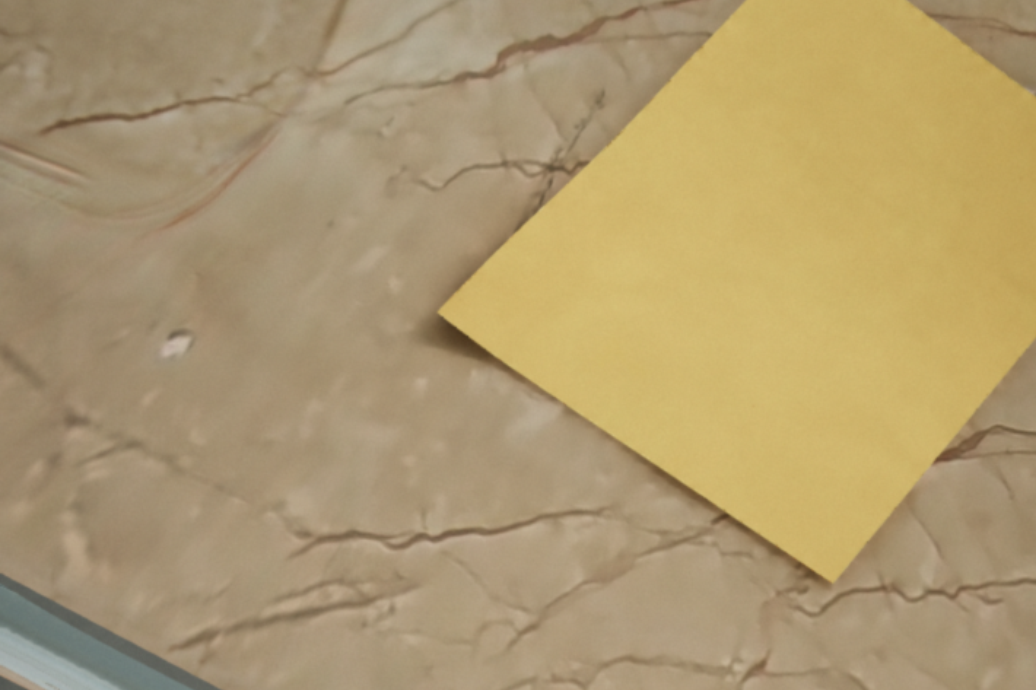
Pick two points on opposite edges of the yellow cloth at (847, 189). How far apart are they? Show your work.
Physical size: about 17.0 cm
Edge pixels: (633, 450), (966, 45)
Apparent size = sqrt((966 - 633)^2 + (450 - 45)^2) = 524 px
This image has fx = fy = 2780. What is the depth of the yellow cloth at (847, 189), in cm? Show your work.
Depth = focal length * physical size / apparent size = 2780 * 17.0 / 524 = 90.2 cm
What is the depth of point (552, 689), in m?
0.865
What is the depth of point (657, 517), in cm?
87.5
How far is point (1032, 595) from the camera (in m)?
0.866
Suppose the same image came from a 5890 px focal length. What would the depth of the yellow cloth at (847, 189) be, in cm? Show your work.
Depth = focal length * physical size / apparent size = 5890 * 17.0 / 524 = 191.1 cm
